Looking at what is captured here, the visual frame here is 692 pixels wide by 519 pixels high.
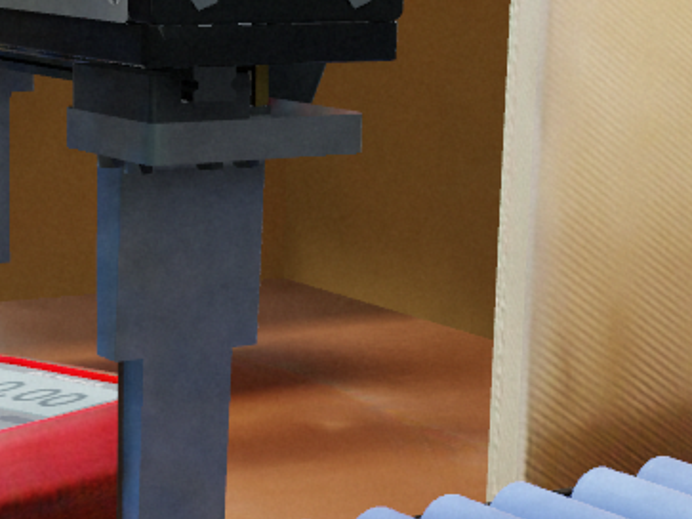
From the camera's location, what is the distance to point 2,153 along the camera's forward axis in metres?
0.400

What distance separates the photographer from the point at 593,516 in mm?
459

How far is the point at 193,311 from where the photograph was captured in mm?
327

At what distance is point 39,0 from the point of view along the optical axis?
31.2 cm

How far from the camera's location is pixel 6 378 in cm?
57.4

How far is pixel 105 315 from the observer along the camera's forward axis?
0.322 m

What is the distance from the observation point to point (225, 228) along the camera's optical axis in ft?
1.074

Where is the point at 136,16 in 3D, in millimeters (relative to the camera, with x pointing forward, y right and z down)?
(290, -29, -33)

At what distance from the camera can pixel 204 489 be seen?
33.5 cm

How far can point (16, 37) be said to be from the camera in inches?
12.56

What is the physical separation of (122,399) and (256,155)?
5.0 centimetres

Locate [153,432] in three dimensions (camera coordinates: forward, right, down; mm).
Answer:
(327, -30, 27)

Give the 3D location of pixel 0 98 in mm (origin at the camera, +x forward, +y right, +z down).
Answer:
(398, -65, -30)
